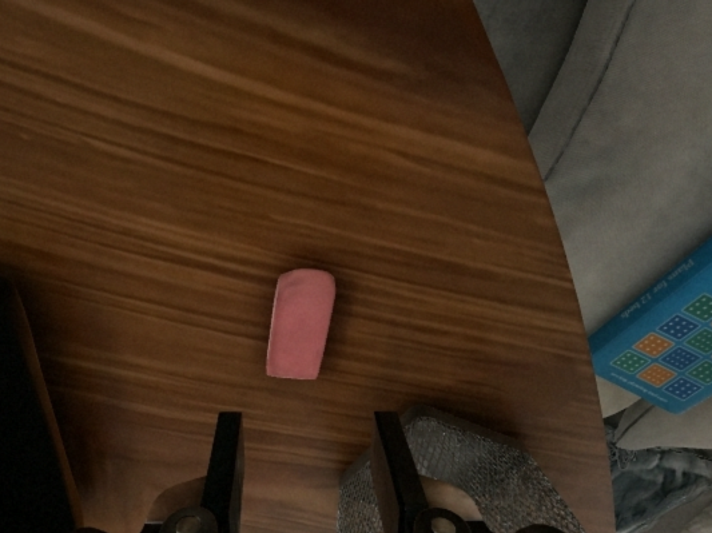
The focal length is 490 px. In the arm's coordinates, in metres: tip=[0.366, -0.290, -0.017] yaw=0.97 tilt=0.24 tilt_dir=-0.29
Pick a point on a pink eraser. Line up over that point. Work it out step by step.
Pink eraser: pixel (298, 358)
Spot straight below the gripper: (297, 345)
Gap right in the image ≈ 0.000 m
Gap up in the image ≈ -0.006 m
Image right, in the arm's axes = (cos(yaw), sin(yaw)) = (cos(0.97), sin(0.97)) = (0.565, 0.825)
Image up, in the arm's axes = (-sin(yaw), cos(yaw)) = (-0.825, 0.565)
Move = gap right × image right + gap up × image up = 0.000 × (0.565, 0.825) + (-0.006) × (-0.825, 0.565) = (0.005, -0.003) m
Goal = tip + move = (0.366, -0.290) + (0.005, -0.003) = (0.371, -0.293) m
Distance to move = √(0.005² + (-0.003)²) = 0.006 m
Lined up before moving (within 0.02 m)? 0.006 < 0.02, so yes
